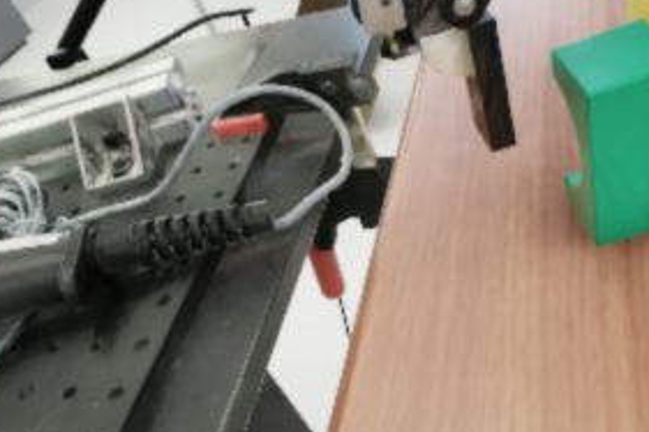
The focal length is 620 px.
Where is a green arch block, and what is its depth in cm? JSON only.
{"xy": [597, 75], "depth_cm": 17.0}
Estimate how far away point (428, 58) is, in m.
0.16
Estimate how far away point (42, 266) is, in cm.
28.4
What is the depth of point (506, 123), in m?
0.17
